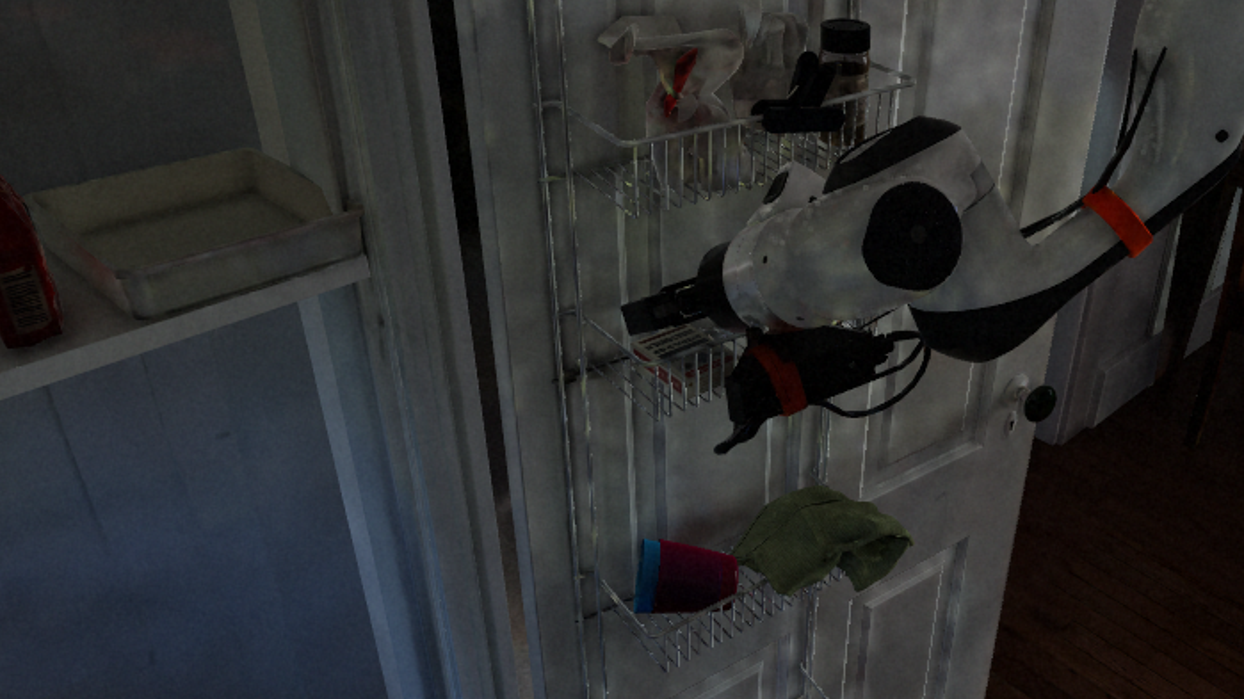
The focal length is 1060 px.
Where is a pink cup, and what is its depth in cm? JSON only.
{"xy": [702, 587], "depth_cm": 108.7}
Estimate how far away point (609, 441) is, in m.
1.038
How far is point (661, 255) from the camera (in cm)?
98.3
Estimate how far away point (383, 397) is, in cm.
93.1
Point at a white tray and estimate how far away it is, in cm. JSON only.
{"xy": [148, 214], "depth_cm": 89.9}
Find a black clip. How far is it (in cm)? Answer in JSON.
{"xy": [792, 116], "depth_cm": 83.5}
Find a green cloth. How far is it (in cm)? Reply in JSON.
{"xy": [807, 525], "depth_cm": 108.2}
